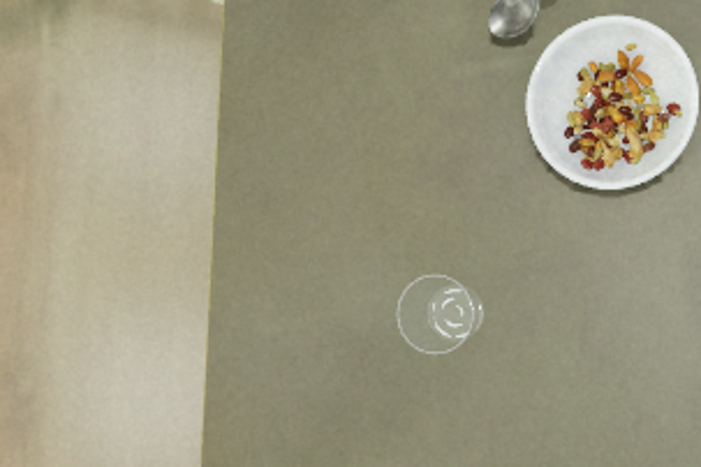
What width must the gripper clear to close on the clear cup located at column 445, row 308?
(A) 0.08 metres
(B) 0.17 metres
=> (A) 0.08 metres
How far from the white bowl located at column 558, row 93 is the clear cup located at column 445, row 308?
(A) 0.25 metres
(B) 0.07 metres
(C) 0.13 metres
(D) 0.46 metres
=> (A) 0.25 metres
For this image, determine the depth of the clear cup located at column 445, row 308.
(A) 1.37 metres
(B) 2.14 metres
=> (A) 1.37 metres
Width across the white bowl located at column 558, row 93, please.
(A) 0.16 metres
(B) 0.07 metres
(C) 0.11 metres
=> (A) 0.16 metres
Compute the depth of the spoon located at column 519, row 12 in camera coordinates.
(A) 4.58 metres
(B) 2.42 metres
(C) 1.28 metres
=> (C) 1.28 metres
